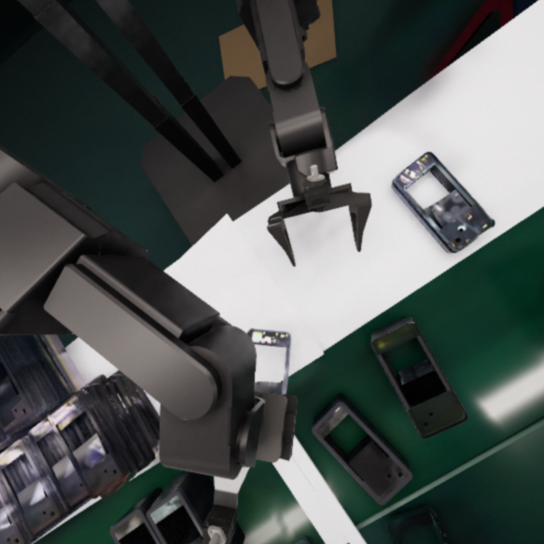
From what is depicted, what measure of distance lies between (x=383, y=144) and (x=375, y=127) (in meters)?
0.04

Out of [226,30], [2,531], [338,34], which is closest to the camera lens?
[2,531]

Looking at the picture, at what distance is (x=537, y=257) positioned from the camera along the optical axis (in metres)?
0.35

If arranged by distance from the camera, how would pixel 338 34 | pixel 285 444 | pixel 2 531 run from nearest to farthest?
pixel 285 444
pixel 2 531
pixel 338 34

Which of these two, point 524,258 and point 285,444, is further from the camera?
point 524,258

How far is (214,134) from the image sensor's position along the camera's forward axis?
0.80 meters

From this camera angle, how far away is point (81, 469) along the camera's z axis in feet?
1.42

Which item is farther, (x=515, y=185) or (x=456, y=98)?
(x=456, y=98)

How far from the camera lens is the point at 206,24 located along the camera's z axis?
1.36 metres

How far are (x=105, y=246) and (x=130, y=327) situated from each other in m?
0.08

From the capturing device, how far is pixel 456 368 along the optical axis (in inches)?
14.66

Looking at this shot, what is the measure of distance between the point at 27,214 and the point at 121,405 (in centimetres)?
40.0

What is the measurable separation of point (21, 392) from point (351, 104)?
151.7 centimetres

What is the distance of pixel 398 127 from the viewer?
40.8 centimetres

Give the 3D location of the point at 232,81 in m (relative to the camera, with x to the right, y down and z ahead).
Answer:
(-0.144, -0.810, 1.018)

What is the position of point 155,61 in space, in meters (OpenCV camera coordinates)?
(-0.244, -0.465, 0.548)

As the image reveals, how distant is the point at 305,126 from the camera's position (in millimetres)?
286

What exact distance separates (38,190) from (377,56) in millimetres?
1549

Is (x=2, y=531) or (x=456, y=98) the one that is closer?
(x=456, y=98)

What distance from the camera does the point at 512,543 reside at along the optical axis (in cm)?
33.7

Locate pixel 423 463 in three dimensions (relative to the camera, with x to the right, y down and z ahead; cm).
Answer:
(27.0, 33.2, 37.9)

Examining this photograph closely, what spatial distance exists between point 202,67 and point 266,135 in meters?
0.78

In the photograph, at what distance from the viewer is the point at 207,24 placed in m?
1.36
